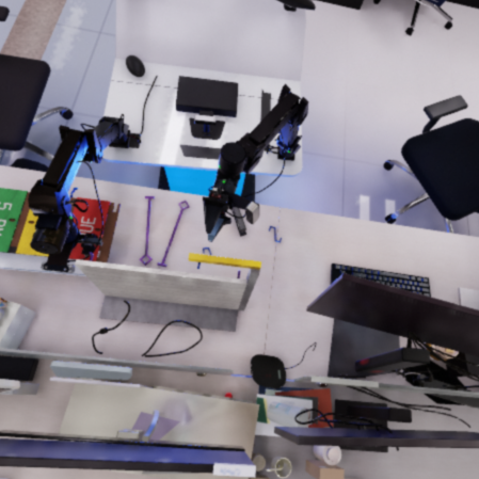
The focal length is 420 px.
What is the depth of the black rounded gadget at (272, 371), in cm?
130.8
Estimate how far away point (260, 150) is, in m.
1.068
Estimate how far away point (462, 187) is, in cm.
209.0
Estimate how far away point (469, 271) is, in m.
1.567
